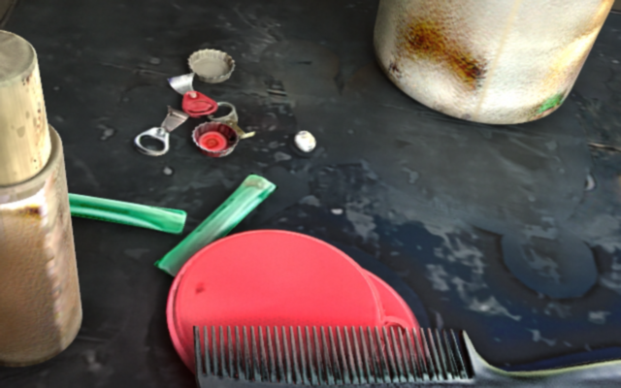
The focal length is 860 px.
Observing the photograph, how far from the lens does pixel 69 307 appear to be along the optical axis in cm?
35.8

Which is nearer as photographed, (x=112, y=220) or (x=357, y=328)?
(x=357, y=328)

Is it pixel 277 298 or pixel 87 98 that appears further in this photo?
pixel 87 98

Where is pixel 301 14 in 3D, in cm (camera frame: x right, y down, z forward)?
(-0.6, -12.2, 58.3)

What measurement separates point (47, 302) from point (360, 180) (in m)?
0.19

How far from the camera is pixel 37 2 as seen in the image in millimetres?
548

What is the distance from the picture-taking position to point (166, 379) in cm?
36.6

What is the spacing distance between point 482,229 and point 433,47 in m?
0.11

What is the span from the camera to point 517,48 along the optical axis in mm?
480

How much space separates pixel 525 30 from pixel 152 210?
22.3 centimetres

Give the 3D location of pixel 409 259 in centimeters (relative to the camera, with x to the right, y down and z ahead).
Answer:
(5.0, 3.3, 43.6)

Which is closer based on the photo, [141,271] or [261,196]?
[141,271]

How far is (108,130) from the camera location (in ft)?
1.55

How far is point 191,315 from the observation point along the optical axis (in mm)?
372

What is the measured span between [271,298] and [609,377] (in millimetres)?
158

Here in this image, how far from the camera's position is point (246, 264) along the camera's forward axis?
0.40 m

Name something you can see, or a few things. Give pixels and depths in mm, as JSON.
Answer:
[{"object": "green plastic tube", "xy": [219, 229], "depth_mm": 422}, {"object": "crown cap", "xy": [213, 141], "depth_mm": 476}, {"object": "black comb", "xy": [570, 378], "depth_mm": 386}]

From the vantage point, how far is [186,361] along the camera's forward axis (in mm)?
358
